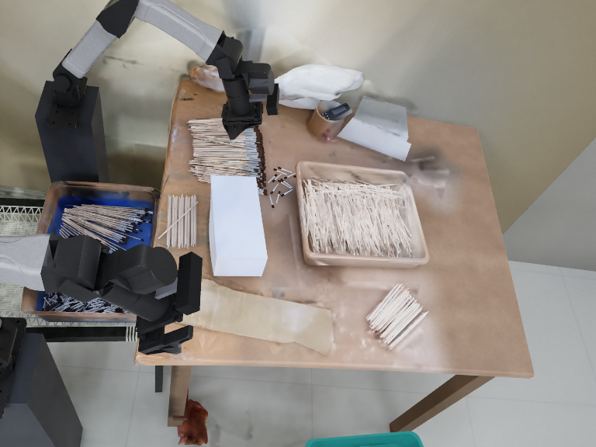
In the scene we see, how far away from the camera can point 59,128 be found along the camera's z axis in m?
1.38

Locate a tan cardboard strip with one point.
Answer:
(281, 317)

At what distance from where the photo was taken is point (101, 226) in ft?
5.01

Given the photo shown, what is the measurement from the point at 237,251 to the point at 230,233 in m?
0.05

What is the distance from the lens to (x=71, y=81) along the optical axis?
1.33 meters

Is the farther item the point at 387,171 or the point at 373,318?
the point at 387,171

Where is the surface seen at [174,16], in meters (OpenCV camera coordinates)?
(-0.267, -0.448, 1.144)

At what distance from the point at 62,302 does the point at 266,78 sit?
2.534 feet

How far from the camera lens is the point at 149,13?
3.736 feet

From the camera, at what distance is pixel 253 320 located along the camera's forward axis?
3.878 feet

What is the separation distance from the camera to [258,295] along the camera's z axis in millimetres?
1218

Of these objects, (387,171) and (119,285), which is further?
(387,171)

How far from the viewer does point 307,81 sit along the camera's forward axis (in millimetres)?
1519

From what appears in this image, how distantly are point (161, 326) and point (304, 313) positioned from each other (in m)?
0.46

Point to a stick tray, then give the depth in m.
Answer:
(334, 220), 1.373 m

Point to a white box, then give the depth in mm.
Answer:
(382, 117), 1552 mm

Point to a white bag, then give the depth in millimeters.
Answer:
[322, 81], 1541 millimeters

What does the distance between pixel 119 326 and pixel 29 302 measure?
226mm

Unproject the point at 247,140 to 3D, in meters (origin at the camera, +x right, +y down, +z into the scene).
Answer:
(-0.139, -0.229, 1.464)

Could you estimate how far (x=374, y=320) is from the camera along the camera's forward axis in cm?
123.8
